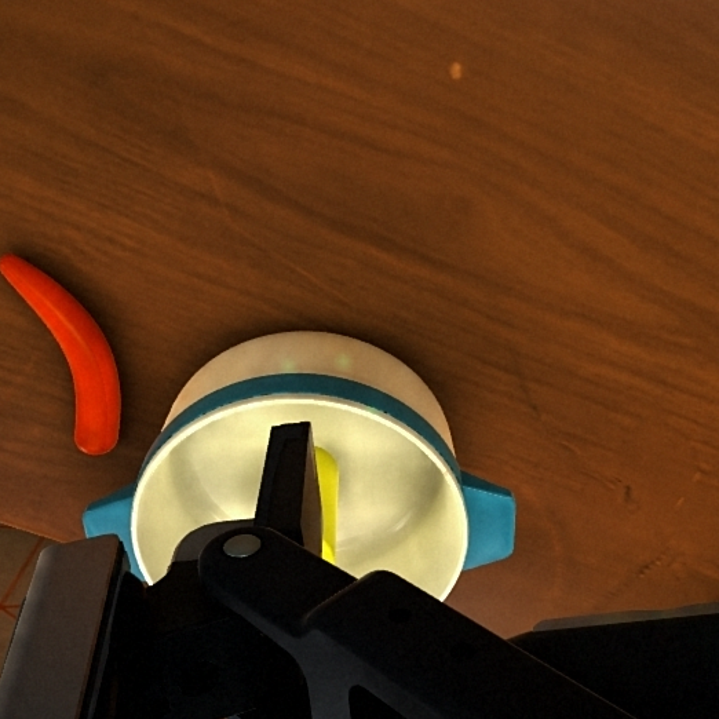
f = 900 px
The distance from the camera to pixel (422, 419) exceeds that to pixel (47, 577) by 8.1 inches.
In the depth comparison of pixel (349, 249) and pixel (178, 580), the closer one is pixel (178, 580).
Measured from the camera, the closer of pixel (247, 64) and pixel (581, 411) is pixel (247, 64).
